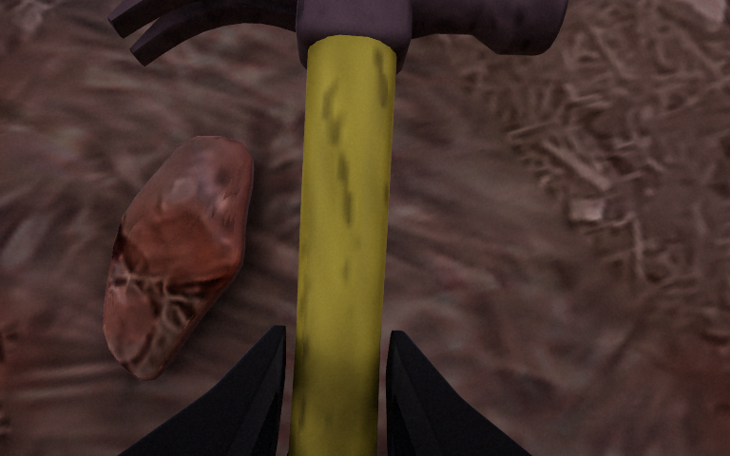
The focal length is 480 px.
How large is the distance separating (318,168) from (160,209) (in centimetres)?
13.9

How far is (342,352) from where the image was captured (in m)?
0.101

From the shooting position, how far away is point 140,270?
21.7cm

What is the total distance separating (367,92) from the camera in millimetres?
111

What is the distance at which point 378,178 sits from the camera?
0.109m

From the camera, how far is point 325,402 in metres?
0.099

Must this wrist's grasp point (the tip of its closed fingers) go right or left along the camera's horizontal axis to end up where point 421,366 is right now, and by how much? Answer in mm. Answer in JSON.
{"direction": "right", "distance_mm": 17}

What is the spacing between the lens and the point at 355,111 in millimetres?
110

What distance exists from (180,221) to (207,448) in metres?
0.176

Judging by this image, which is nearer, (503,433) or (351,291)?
(503,433)

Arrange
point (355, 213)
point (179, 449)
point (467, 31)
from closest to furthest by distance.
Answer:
1. point (179, 449)
2. point (355, 213)
3. point (467, 31)

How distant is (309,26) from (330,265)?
0.056m

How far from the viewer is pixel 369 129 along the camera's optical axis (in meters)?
0.110

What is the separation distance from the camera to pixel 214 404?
0.235 feet

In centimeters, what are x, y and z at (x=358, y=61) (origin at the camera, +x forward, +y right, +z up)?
(11.2, -0.1, 3.9)

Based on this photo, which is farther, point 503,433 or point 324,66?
point 324,66

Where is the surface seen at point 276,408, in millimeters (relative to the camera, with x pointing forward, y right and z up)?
(101, -19, -38)

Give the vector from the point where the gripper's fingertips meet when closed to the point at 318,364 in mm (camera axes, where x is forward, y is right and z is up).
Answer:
(-14, -3, 0)

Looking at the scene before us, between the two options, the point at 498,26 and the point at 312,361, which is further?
the point at 498,26

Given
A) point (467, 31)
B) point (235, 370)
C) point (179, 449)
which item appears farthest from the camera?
point (467, 31)

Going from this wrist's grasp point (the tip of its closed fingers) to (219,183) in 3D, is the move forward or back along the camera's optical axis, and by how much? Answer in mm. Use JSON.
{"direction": "forward", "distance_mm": 114}

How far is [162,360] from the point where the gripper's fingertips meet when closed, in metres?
0.136

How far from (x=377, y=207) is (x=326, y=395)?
4.1 centimetres

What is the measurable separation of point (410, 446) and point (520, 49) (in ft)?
0.329

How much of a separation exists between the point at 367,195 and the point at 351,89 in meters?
0.025

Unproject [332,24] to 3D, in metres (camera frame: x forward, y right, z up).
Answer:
(0.112, -0.008, 0.047)

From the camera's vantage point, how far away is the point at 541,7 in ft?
0.383
